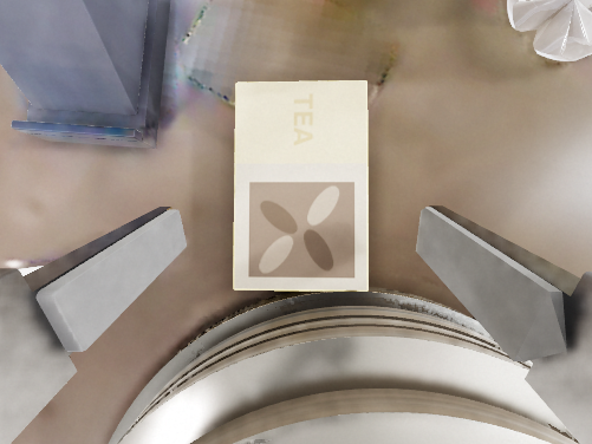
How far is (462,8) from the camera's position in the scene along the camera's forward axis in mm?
118

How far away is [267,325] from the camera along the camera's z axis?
100 mm

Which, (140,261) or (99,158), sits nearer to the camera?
(140,261)

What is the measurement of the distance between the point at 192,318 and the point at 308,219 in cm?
8.1

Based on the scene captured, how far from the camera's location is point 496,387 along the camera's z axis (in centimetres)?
7.7

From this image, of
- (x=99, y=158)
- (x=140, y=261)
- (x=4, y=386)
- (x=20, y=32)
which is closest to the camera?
(x=4, y=386)

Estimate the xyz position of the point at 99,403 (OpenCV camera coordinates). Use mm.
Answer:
(-101, 94, 120)

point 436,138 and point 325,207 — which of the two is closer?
point 325,207

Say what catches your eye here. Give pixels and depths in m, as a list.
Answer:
- printed rectangular packet (323, 154): 0.097 m
- grey disc (141, 400): 0.107 m

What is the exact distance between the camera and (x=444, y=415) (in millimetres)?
68

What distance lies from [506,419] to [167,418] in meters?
0.112

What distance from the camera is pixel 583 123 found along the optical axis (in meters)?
0.114

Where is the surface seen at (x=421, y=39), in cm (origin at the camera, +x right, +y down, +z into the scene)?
(6.5, -9.5, 11.8)

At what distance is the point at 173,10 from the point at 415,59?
132 millimetres

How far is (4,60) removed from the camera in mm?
99

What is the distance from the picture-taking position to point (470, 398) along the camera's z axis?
77 millimetres

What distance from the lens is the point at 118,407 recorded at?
119 millimetres

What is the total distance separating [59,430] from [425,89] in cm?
25.9
